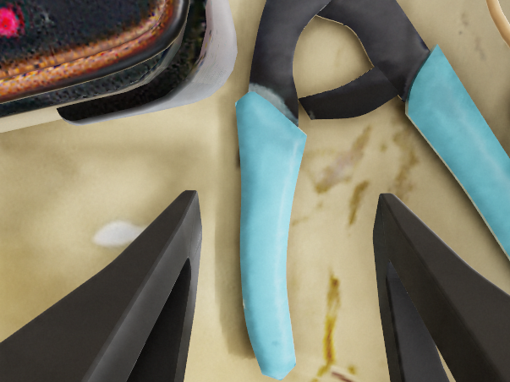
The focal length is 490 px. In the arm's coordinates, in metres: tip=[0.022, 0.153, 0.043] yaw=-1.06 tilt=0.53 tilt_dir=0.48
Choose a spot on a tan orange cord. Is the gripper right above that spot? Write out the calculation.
Tan orange cord: pixel (496, 13)
Spot straight below the gripper: (284, 186)
Error right in the picture: about 0.041 m
Error up in the picture: about 0.043 m
Picture right, in the arm's axes = (cos(yaw), sin(yaw)) = (cos(-1.06), sin(-1.06)) = (0.489, -0.872)
Picture up, in the arm's axes = (-sin(yaw), cos(yaw)) = (0.872, 0.489)
Move = error right * picture right + error up * picture up = 0.041 * (0.489, -0.872) + 0.043 * (0.872, 0.489) = (0.058, -0.015) m
New position = tip + move = (0.022, 0.153) + (0.058, -0.015) = (0.080, 0.138) m
Distance to move = sqrt(0.058^2 + (-0.015)^2) = 0.060 m
Lined up (within 0.02 m)? 0.060 >= 0.02, so no
